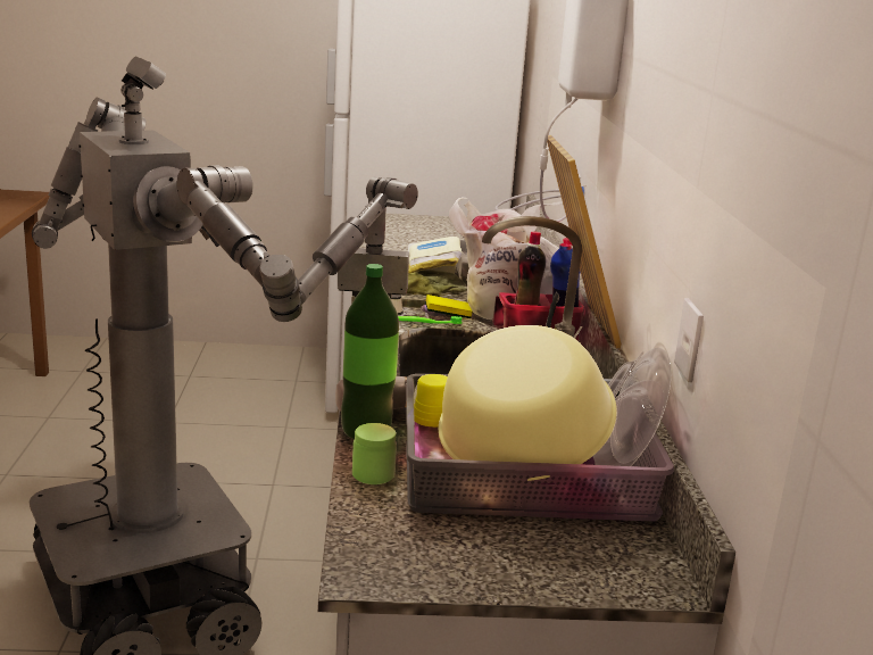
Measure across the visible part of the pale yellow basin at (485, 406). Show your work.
Real size ~ 28.8 cm
Edge pixels: (444, 390), (613, 397)
Size in pixels = sqrt((613 - 444)**2 + (397 - 390)**2) = 169 px
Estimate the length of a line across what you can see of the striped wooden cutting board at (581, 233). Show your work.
Real size ~ 42.1 cm
Edge pixels: (558, 143), (607, 334)
Size in pixels = sqrt((607 - 558)**2 + (334 - 143)**2) = 197 px
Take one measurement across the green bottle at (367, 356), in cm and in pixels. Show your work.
Real size ~ 9.8 cm
Edge pixels: (343, 356), (397, 358)
Size in pixels = sqrt((397 - 343)**2 + (358 - 356)**2) = 54 px
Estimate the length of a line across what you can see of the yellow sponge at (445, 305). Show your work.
Real size ~ 12.0 cm
Edge pixels: (425, 302), (472, 311)
Size in pixels = sqrt((472 - 425)**2 + (311 - 302)**2) = 48 px
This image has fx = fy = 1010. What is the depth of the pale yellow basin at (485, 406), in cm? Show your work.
Distance from the camera = focal length * real size / size in pixels = 1010 * 28.8 / 169 = 172.1 cm
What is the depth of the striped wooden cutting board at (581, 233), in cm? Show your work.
Distance from the camera = focal length * real size / size in pixels = 1010 * 42.1 / 197 = 215.8 cm
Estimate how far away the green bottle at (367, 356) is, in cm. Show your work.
Distance from the camera = focal length * real size / size in pixels = 1010 * 9.8 / 54 = 183.3 cm
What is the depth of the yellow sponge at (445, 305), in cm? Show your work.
Distance from the camera = focal length * real size / size in pixels = 1010 * 12.0 / 48 = 252.5 cm
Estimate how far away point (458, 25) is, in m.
3.446
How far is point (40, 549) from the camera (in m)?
2.749
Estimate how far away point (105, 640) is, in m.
2.379
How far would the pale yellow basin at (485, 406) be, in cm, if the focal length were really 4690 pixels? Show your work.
Distance from the camera = focal length * real size / size in pixels = 4690 * 28.8 / 169 = 799.2 cm
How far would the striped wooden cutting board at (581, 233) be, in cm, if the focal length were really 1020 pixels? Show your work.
Distance from the camera = focal length * real size / size in pixels = 1020 * 42.1 / 197 = 218.0 cm
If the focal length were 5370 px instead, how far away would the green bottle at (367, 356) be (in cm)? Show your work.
Distance from the camera = focal length * real size / size in pixels = 5370 * 9.8 / 54 = 974.6 cm
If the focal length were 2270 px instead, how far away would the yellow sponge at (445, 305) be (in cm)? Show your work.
Distance from the camera = focal length * real size / size in pixels = 2270 * 12.0 / 48 = 567.5 cm
